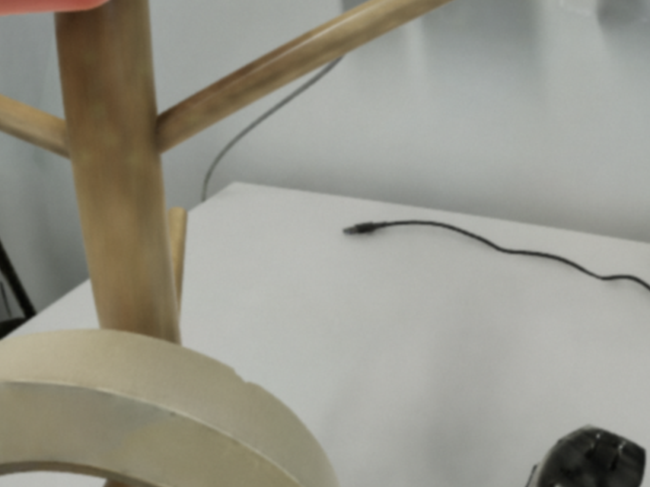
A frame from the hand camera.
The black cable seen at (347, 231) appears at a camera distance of 59.9 centimeters.
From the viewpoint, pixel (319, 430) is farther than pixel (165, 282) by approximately 19.8 centimeters.
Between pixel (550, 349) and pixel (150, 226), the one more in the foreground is pixel (150, 226).
